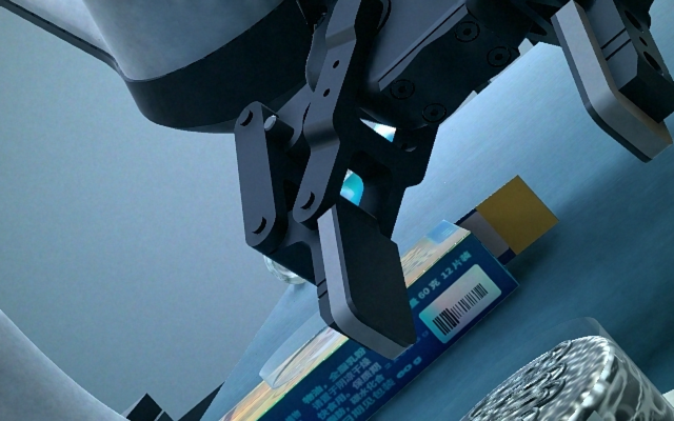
Does the camera see the spot at pixel [609, 58] at a greater distance than the spot at pixel [622, 199]? No.
The spot at pixel [414, 401] is how far from the camera? 51.9 cm.
Depth to the spot at pixel [489, 412], please. 29.0 cm.
Can you tell how far the spot at pixel [429, 40] is from the camera? 34.9 cm.
which one is more distant the spot at pixel [486, 294] or the spot at pixel [412, 27] The spot at pixel [486, 294].
